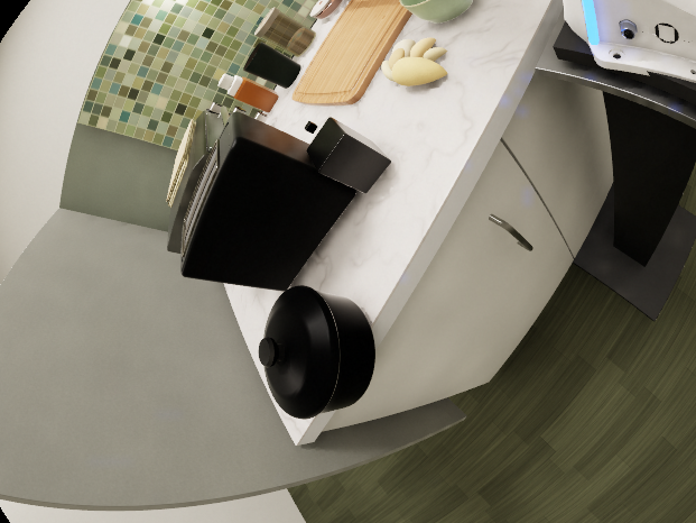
Can you tell me whether the bottle located at (262, 95) or the wooden cutting board located at (352, 44) is closer to the camera?
Answer:
The wooden cutting board is nearer.
Depth-wise, which is further back, the black box located at (343, 161) or the point at (323, 88)?
Answer:
The point at (323, 88) is further.
please estimate depth for the beige toy food located at (404, 69)
[m] No need to be exact.
Answer:
It's roughly 0.33 m from the lens.
What's the depth to the black toaster located at (263, 185) in m? No need to be exact.
Answer:
Its depth is about 0.32 m.
Depth reading at the point at (192, 140) in m? No need to be exact.
Answer:
The point at (192, 140) sits about 0.55 m away.
Work out how far the black toaster located at (263, 185) is from the black box located at (343, 161). [m] No need to be exact.
Answer:
I'd say 0.10 m.
Measure how far the bottle located at (262, 95) and the beige toy food located at (404, 69) are from each other. [m] No need to be exact.
Answer:
It comes to 0.56 m.
Let me know the depth of the point at (86, 464). [m] No need to be exact.
Answer:
About 0.20 m from the camera.
